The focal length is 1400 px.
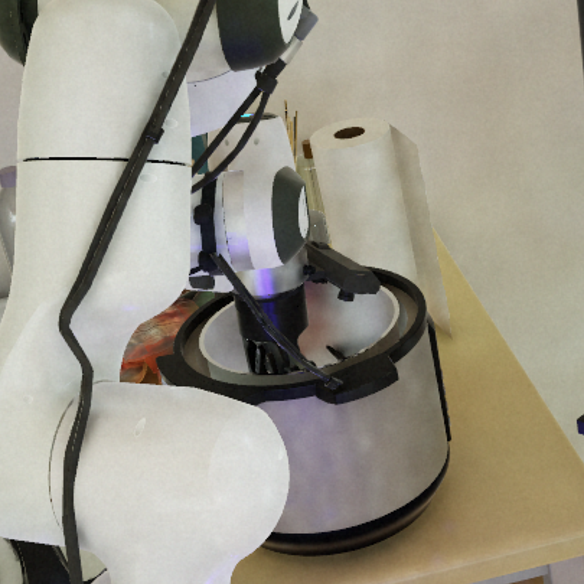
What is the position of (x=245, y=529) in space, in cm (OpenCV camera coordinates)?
(-2.7, 14.1, 83.0)

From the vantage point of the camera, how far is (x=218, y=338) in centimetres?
154.8

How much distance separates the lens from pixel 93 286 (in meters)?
0.847

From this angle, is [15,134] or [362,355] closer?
[362,355]

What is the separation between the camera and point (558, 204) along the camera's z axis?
2.285 m

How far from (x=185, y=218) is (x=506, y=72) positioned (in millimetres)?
1386

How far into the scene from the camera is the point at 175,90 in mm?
845

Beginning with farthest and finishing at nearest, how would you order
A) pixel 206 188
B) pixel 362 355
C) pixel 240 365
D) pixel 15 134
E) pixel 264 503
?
1. pixel 15 134
2. pixel 240 365
3. pixel 362 355
4. pixel 206 188
5. pixel 264 503

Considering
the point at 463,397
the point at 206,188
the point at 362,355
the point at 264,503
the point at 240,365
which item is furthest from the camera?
the point at 463,397

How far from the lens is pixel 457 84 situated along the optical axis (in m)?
2.175

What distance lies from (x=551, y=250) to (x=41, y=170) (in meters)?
1.574

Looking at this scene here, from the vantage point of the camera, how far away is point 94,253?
839 millimetres

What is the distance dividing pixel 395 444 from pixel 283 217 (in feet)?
0.947

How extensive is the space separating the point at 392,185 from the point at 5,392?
3.330ft

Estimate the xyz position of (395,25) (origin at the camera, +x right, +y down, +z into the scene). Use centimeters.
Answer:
(15.6, -40.0, 212.1)

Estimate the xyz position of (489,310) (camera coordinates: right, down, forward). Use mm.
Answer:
(330, 31, 2347)

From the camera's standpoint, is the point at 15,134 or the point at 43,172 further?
the point at 15,134

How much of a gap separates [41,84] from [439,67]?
137.2cm

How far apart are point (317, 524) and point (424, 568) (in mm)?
120

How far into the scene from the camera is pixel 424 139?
86.75 inches

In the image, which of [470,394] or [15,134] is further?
[15,134]

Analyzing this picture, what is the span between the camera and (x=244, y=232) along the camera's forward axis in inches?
50.92

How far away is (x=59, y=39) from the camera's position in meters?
0.854
